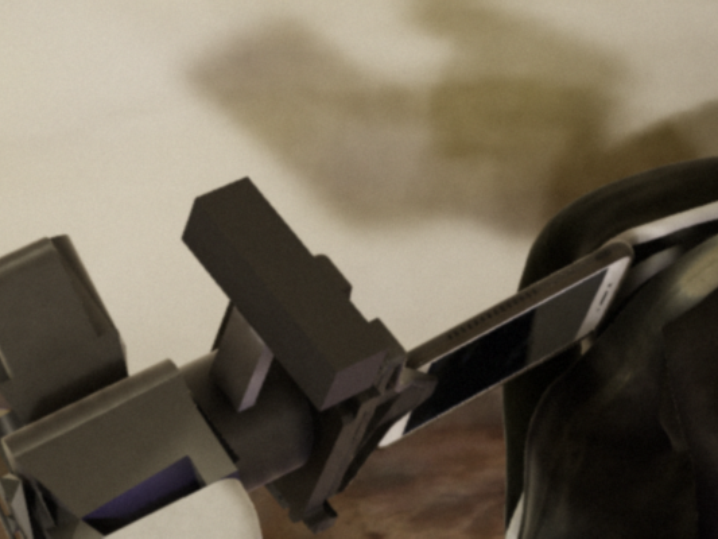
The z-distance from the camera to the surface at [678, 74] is 4 feet.
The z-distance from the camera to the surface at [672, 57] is 4 feet.
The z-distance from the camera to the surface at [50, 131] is 4 feet.
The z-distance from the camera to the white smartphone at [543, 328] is 4 feet.
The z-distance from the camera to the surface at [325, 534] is 5 feet.
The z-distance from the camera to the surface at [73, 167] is 4 feet.
